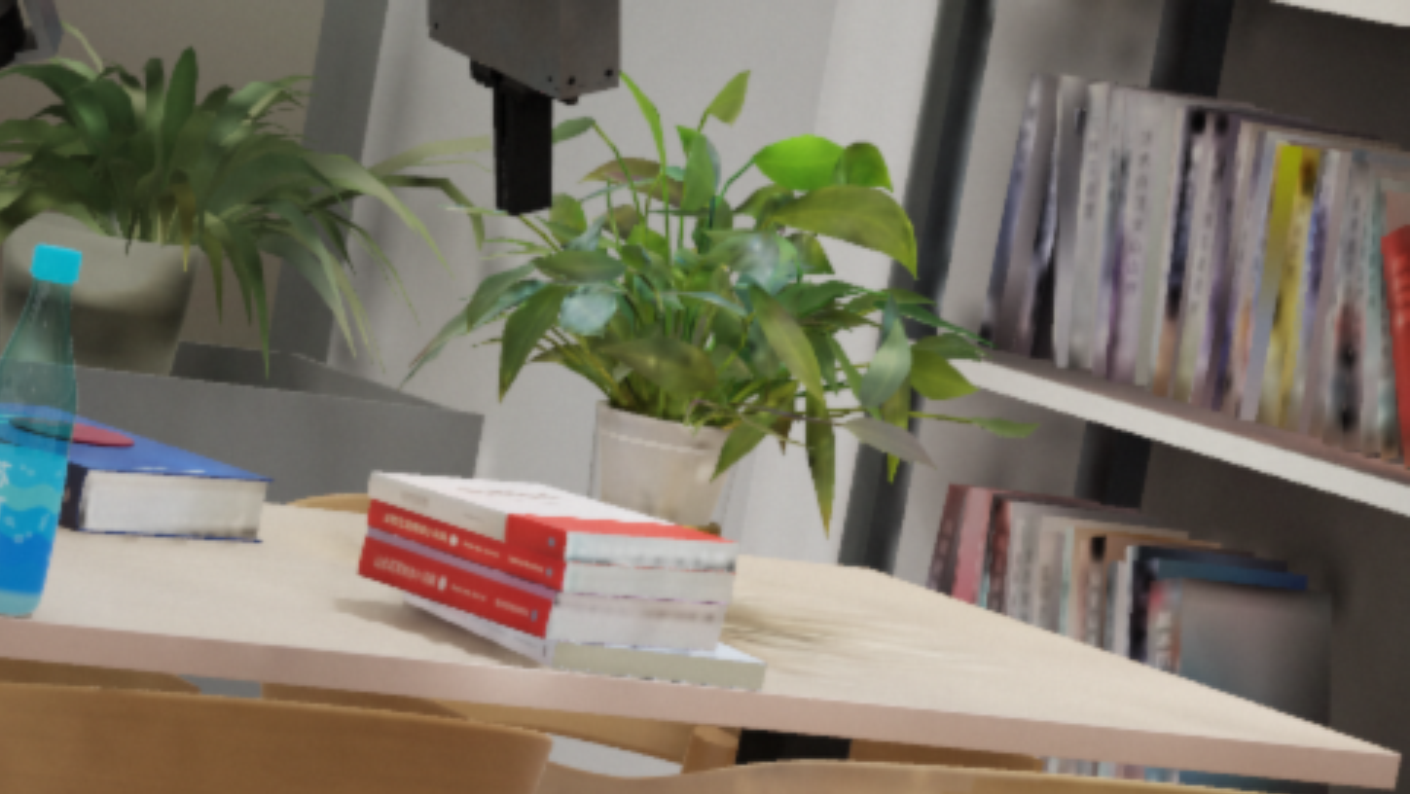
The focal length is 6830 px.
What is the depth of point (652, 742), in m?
5.335
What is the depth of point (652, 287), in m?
4.636
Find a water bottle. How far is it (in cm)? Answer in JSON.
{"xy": [45, 398], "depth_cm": 419.7}
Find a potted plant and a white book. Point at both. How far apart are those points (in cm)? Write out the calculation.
Potted plant: at (786, 340), depth ≈ 457.4 cm
White book: at (632, 658), depth ≈ 442.5 cm
Difference across the image ≈ 24.0 cm
Depth difference = 457.4 - 442.5 = 14.9 cm
Distance = √(difference across the image² + depth difference²) = √(24.0² + 14.9²) = 28.2 cm
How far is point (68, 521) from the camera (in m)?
4.689
